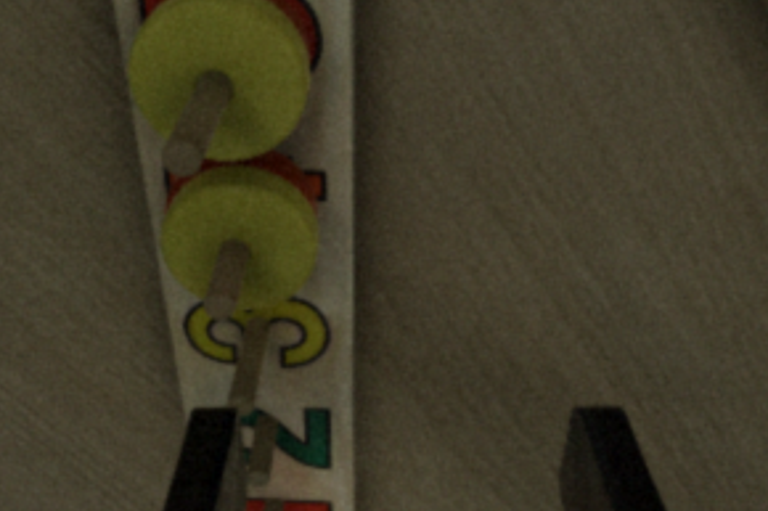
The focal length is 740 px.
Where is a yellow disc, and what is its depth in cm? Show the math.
Position in the image: (215, 43)
Edge pixels: (156, 8), (285, 137)
Size in the image = √((285 - 156)² + (137 - 8)²) = 182 px
Actual size ≈ 3.6 cm
Distance from the camera = focal length · actual size / size in the image = 740 · 3.6 / 182 = 14.6 cm
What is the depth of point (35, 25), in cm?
18.2
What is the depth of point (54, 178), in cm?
20.5
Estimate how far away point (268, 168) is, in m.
0.175
